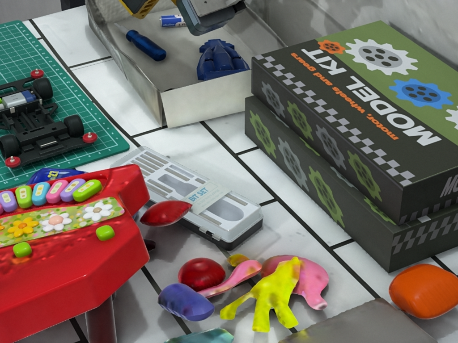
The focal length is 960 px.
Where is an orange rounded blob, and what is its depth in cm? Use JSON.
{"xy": [436, 294], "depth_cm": 69.0}
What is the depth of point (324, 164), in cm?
80.4
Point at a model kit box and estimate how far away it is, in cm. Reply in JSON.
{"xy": [392, 157], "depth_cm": 74.5}
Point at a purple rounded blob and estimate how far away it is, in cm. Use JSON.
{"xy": [195, 307], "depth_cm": 66.8}
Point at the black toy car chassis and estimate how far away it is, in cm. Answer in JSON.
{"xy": [30, 143], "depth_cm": 87.7}
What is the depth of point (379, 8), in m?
0.949
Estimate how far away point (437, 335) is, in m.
0.702
